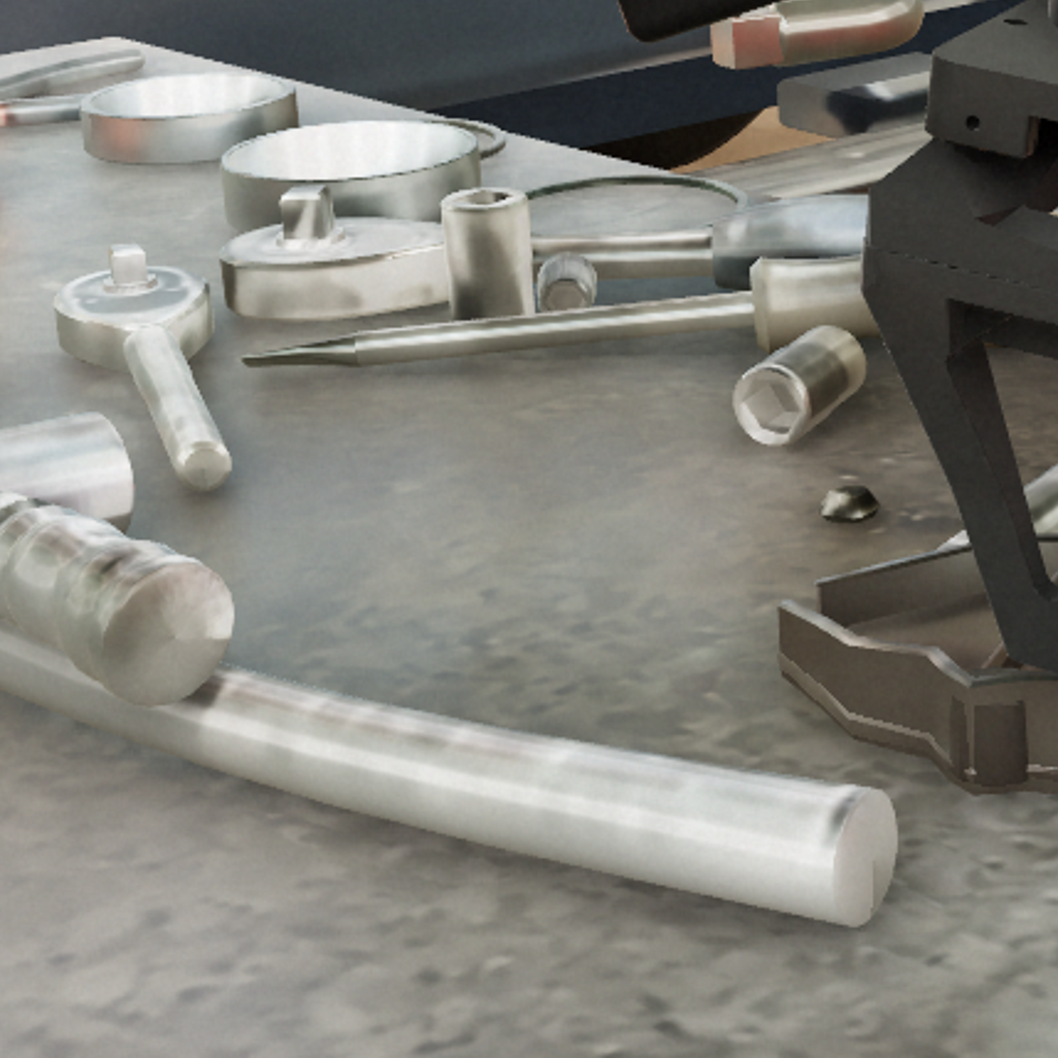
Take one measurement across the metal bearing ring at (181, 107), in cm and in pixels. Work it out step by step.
Real size ~ 7.4 cm
Opposite edges: (81, 126), (298, 111)
Apparent size = sqrt((298 - 81)**2 + (126 - 111)**2) = 218 px
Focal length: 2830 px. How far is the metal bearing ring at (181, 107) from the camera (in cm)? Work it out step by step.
Depth = focal length * real size / apparent size = 2830 * 7.4 / 218 = 96.1 cm
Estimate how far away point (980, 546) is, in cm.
46.6
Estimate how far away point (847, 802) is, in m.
0.449
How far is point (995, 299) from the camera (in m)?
0.434
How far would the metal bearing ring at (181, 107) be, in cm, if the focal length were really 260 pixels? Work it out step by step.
Depth = focal length * real size / apparent size = 260 * 7.4 / 218 = 8.8 cm
